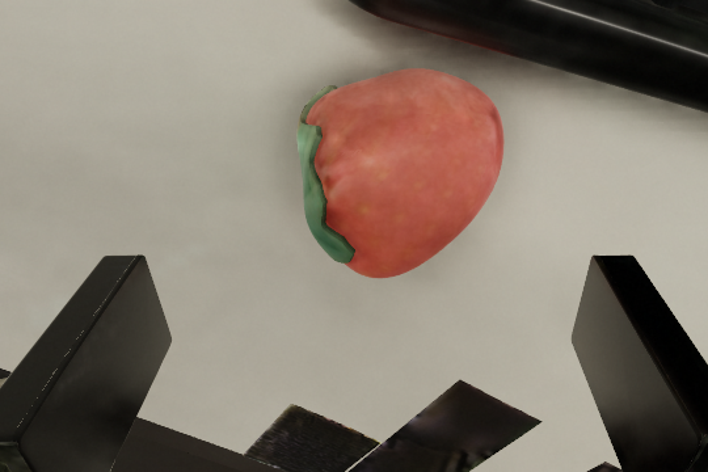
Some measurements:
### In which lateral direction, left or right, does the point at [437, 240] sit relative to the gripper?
Right

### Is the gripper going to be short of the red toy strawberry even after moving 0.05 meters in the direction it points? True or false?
False

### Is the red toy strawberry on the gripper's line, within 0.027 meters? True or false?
True

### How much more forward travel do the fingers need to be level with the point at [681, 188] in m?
0.06 meters

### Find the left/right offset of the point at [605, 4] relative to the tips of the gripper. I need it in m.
0.05 meters to the right

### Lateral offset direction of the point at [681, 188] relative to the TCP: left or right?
Right

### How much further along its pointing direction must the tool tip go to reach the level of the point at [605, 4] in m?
0.04 meters

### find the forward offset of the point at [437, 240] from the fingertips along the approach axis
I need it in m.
0.02 meters

